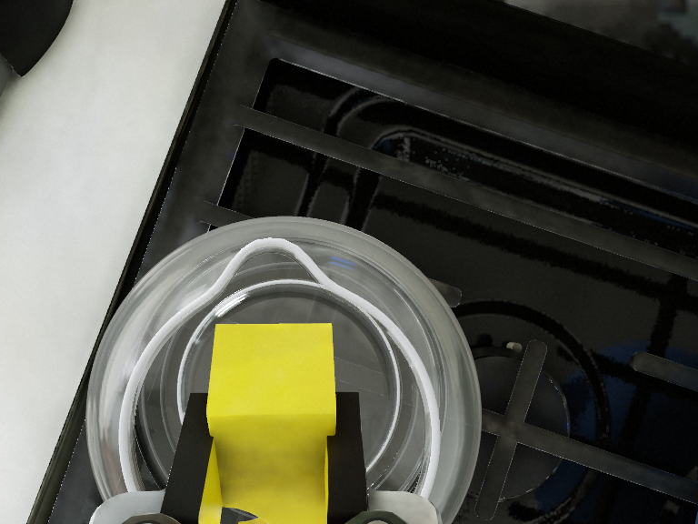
Q: please estimate depth for point (593, 27)
A: about 318 mm
Q: please estimate depth for point (639, 177)
A: about 411 mm
Q: please estimate depth for point (473, 241)
A: about 460 mm
Q: please estimate depth for point (506, 319)
A: about 454 mm
Q: please estimate depth for point (32, 141)
A: about 423 mm
Q: please estimate depth for point (94, 340)
A: about 418 mm
Q: camera to point (515, 146) distance pls
A: about 449 mm
